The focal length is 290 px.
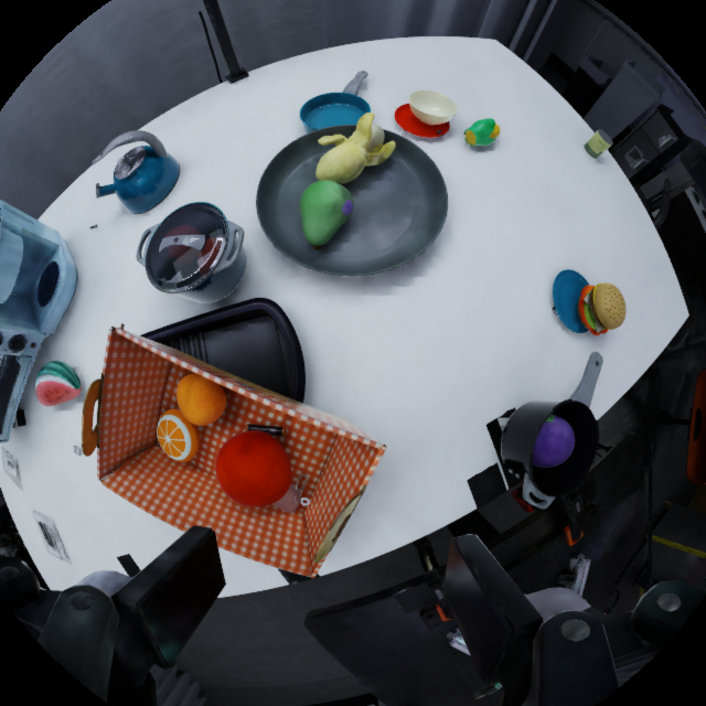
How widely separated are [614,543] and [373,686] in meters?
0.494

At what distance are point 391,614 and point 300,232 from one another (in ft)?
1.767

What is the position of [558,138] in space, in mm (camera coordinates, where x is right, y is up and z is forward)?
(429, 447, 391)

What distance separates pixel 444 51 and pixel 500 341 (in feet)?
2.303

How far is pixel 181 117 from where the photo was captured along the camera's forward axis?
1.277ft

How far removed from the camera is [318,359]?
0.354 meters

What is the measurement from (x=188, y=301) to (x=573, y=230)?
0.617 metres

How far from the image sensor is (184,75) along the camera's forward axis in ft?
1.841

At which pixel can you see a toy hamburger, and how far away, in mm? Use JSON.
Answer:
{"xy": [601, 314], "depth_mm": 303}

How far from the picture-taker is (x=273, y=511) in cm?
30.6

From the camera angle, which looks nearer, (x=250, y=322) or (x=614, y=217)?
(x=250, y=322)

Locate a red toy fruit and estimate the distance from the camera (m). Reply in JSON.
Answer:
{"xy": [263, 477], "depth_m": 0.238}

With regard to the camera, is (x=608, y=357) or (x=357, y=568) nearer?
(x=608, y=357)

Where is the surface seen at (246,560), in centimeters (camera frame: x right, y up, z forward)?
(-15.3, -29.9, 33.2)

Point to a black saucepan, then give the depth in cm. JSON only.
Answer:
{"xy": [512, 442], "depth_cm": 30.1}

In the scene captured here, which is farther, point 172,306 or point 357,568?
point 357,568

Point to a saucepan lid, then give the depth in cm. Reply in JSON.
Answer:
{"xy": [170, 253], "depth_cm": 27.1}

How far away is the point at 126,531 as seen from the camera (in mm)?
330

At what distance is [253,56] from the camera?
0.631 metres

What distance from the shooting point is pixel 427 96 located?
0.357m

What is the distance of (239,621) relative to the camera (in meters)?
1.012
